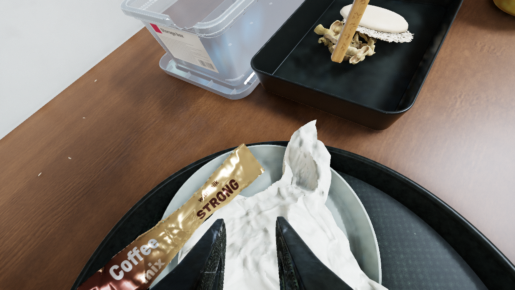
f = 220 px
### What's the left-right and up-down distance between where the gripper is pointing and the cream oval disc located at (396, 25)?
Right by 182 millimeters, then up by 95 millimeters.

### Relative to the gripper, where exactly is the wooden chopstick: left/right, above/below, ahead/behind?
Right by 56 millimeters, then up by 66 millimeters, then forward by 75 millimeters.

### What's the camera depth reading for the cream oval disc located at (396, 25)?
About 272 millimeters.

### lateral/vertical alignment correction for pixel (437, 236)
Right by 149 millimeters, then down by 66 millimeters.

